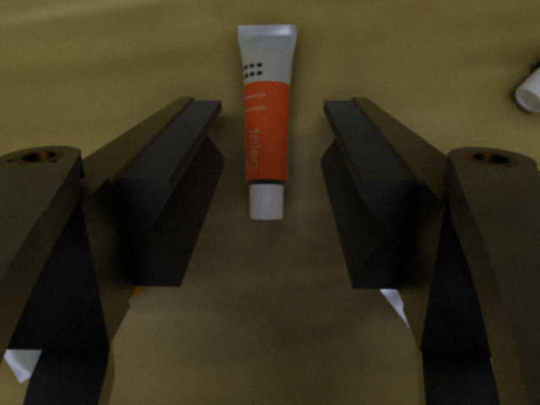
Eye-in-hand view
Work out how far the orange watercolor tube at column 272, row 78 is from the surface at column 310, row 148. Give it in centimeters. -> Straight line: 2.6cm.
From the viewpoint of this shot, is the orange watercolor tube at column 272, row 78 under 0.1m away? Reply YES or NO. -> NO
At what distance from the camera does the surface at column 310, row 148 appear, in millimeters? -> It's 145mm away.
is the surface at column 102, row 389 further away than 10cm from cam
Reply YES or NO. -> NO
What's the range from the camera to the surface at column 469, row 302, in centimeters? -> 5.5cm or so.
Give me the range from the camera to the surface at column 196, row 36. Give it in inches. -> Somewhere near 5.8in.
